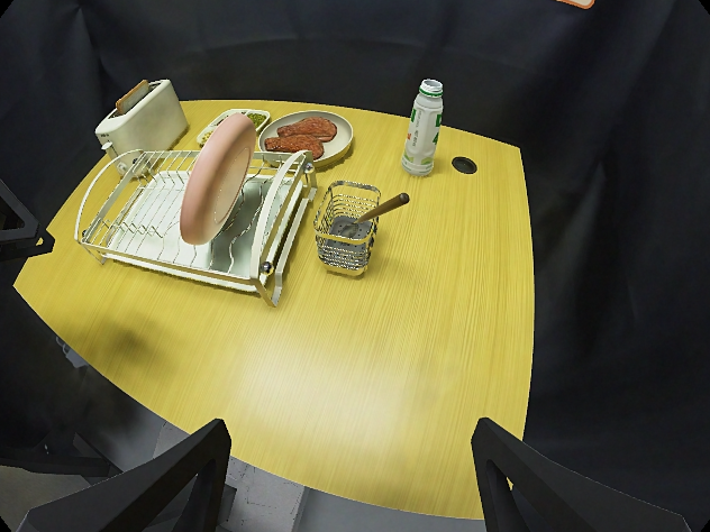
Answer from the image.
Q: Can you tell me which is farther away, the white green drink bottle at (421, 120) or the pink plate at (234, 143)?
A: the white green drink bottle
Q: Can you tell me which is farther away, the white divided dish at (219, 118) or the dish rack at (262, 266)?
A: the white divided dish
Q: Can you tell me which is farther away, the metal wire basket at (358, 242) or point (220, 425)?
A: the metal wire basket at (358, 242)
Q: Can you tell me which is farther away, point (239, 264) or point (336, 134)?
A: point (336, 134)
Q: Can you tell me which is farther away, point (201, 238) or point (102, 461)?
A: point (102, 461)
